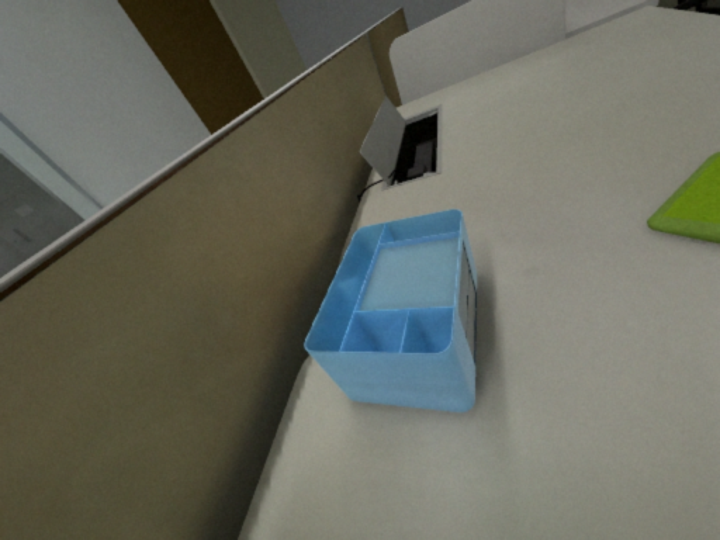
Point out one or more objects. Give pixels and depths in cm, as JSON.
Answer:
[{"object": "light blue desk organizer", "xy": [414, 291], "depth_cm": 29.5}]

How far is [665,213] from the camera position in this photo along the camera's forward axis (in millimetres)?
339

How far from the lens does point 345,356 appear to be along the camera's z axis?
10.59 inches

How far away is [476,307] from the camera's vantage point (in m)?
0.36

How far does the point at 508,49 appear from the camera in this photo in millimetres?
1029

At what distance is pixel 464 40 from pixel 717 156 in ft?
3.08

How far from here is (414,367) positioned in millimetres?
250

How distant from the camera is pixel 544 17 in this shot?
95.8 cm

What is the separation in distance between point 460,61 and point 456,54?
28mm

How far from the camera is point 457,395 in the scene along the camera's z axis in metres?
0.27

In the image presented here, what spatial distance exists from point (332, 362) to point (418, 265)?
0.13 meters

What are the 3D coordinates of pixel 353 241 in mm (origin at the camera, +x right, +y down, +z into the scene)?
(-8, -38, 403)

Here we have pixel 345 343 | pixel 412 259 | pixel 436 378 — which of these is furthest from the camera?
pixel 412 259

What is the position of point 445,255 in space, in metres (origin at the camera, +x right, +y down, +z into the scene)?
(0.089, -0.015, 0.316)

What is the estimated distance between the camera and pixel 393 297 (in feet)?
0.99

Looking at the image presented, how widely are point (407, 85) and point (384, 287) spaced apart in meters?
1.12

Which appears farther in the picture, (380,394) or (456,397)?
(380,394)

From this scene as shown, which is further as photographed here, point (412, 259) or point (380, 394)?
point (412, 259)
